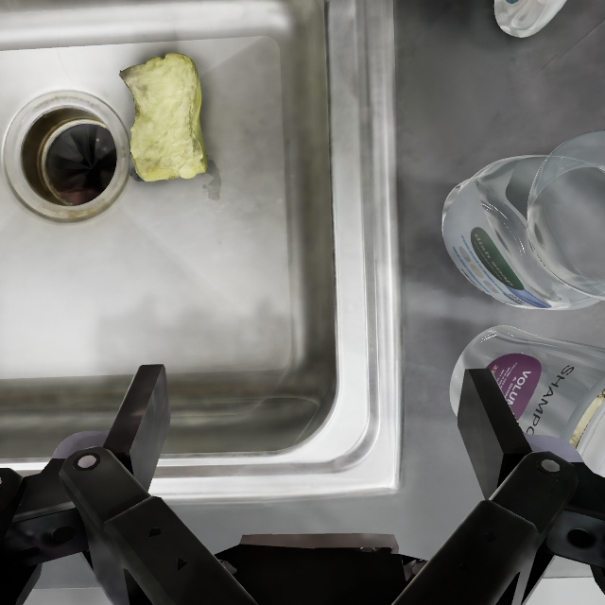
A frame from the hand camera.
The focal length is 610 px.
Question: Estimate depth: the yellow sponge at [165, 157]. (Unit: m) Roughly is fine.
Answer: 0.51 m.

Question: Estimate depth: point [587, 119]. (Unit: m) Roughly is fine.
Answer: 0.39 m.

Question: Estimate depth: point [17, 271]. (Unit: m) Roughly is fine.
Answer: 0.54 m.

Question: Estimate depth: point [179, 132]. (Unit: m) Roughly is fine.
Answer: 0.51 m.

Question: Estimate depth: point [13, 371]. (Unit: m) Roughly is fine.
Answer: 0.54 m.

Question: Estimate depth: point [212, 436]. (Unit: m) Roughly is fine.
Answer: 0.46 m.

